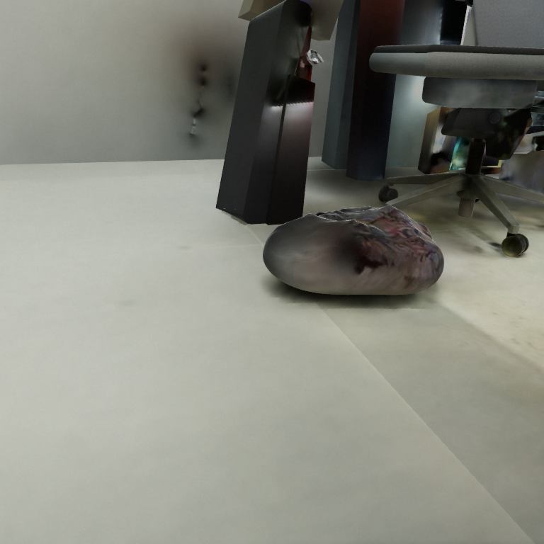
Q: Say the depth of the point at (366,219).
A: 125.8 cm
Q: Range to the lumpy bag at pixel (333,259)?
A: 111.6 cm
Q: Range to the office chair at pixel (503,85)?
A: 151.1 cm
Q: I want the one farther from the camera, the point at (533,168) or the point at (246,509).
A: the point at (533,168)
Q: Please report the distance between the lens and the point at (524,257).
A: 150.9 cm
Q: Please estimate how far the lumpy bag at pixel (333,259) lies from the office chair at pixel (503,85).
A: 84.5 cm
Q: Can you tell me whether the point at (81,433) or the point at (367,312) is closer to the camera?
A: the point at (81,433)
